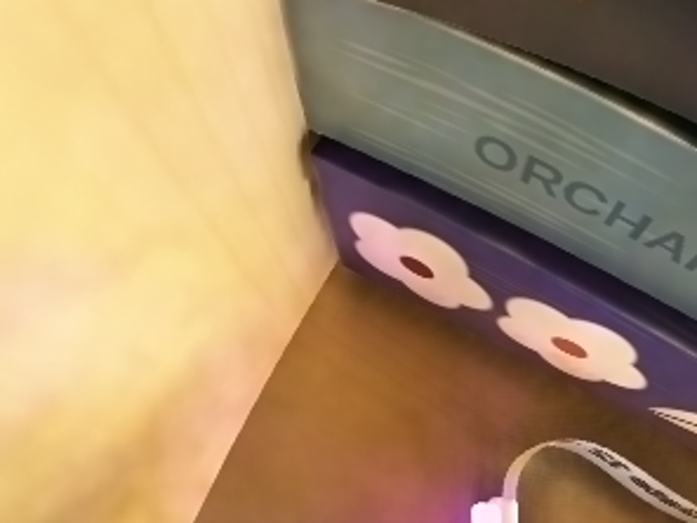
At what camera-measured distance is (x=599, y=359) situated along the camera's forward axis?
0.104m

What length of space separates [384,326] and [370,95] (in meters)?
0.072

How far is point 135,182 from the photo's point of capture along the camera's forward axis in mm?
67

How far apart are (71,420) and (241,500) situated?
6.8 cm

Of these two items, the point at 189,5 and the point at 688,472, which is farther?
the point at 688,472

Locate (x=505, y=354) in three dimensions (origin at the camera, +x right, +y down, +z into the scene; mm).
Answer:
(36, 21, 137)

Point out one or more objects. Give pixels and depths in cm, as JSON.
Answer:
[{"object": "grey book", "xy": [420, 109], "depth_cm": 7.7}, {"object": "purple book", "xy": [493, 283], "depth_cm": 10.2}]

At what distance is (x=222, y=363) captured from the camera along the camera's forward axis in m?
0.112

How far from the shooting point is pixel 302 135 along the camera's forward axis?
0.100 meters

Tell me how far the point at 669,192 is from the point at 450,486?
0.088 meters

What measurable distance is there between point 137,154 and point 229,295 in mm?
42

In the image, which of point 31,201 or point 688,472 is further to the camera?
point 688,472

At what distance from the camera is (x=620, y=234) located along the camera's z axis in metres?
0.075

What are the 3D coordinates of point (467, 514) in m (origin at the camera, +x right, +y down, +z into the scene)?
(0.025, 0.055, 0.124)

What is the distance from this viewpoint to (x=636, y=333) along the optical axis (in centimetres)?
8.5

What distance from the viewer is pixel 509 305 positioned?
0.349 feet

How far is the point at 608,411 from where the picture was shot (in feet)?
0.423

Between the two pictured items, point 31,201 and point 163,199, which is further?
point 163,199
